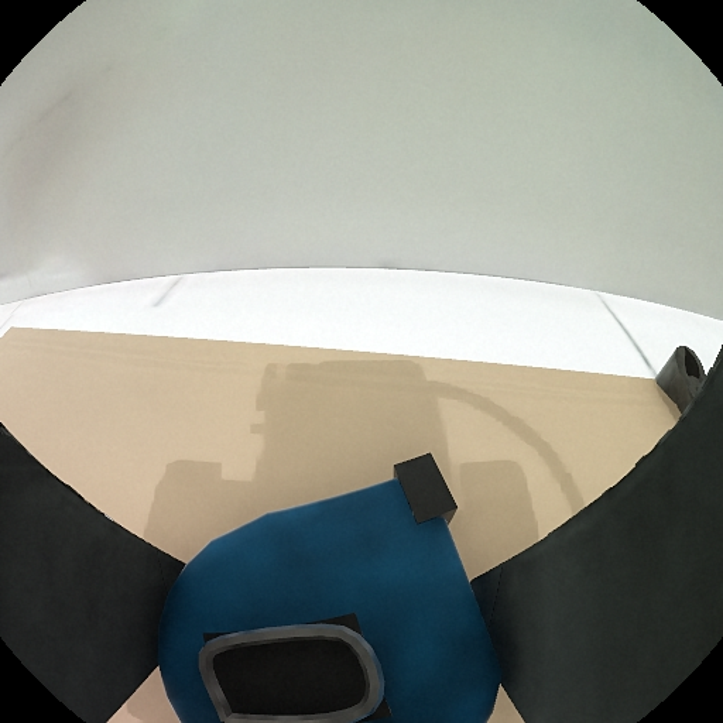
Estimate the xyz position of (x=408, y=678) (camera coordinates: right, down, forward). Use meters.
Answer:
(0.007, 0.049, 0.030)

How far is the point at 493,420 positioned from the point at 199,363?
0.12 metres

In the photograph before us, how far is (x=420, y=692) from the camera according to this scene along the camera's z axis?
0.03 metres

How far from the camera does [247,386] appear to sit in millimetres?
117

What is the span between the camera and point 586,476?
8.2 cm

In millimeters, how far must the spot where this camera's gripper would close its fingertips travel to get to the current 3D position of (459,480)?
49

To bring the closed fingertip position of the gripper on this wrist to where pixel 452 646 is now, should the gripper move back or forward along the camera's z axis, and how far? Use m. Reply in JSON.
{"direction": "back", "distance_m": 0.023}

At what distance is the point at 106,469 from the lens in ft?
0.28

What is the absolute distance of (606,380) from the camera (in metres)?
0.11

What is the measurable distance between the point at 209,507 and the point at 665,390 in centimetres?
19.5

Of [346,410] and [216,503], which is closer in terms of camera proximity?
[216,503]

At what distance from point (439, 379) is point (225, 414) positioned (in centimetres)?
8.2

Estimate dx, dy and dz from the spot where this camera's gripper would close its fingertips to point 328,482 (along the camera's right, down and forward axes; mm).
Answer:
(-2, -12, 31)

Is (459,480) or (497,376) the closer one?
(459,480)

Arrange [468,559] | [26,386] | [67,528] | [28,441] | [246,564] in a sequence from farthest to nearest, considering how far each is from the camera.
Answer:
[26,386]
[28,441]
[468,559]
[246,564]
[67,528]

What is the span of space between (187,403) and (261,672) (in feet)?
0.33

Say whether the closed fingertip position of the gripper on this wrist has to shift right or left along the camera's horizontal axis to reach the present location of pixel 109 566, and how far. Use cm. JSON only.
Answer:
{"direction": "left", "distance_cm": 3.2}

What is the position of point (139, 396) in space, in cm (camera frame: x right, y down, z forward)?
(-9.8, 1.5, 11.3)

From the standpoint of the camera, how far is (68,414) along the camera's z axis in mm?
104

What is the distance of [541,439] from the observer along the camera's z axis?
9.5cm

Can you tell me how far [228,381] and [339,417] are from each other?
0.162ft

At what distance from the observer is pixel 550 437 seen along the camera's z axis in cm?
9.5

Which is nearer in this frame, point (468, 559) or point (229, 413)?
point (468, 559)

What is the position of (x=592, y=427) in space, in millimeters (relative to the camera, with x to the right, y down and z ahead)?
(89, 25, 96)

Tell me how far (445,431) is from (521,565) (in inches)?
2.48

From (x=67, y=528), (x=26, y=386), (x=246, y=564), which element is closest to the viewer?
(x=67, y=528)

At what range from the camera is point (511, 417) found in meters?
0.10
